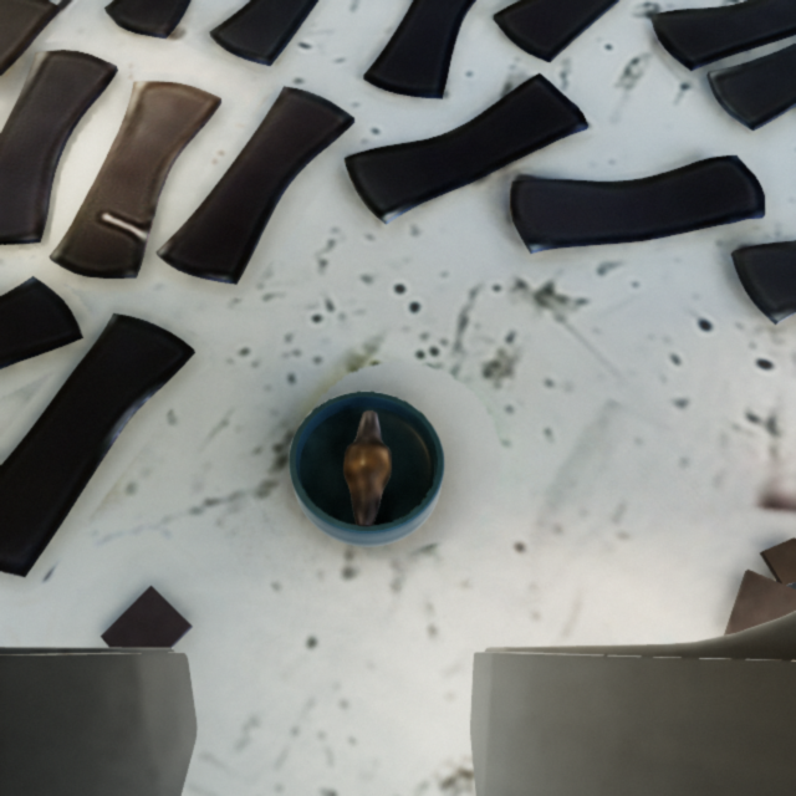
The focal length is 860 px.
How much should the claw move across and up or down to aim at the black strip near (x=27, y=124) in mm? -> 85 left and 36 up
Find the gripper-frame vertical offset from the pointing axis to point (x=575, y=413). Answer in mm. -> 17 down
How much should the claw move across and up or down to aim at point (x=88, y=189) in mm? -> 69 left and 23 up
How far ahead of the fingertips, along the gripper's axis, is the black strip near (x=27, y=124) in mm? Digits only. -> 153
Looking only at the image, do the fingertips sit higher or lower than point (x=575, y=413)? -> lower
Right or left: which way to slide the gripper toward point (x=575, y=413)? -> right
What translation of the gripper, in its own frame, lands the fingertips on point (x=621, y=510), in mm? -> 54 right, 31 down and 82 forward
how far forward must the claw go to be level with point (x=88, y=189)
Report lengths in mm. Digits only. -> 142
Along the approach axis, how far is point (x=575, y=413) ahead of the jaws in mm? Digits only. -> 98
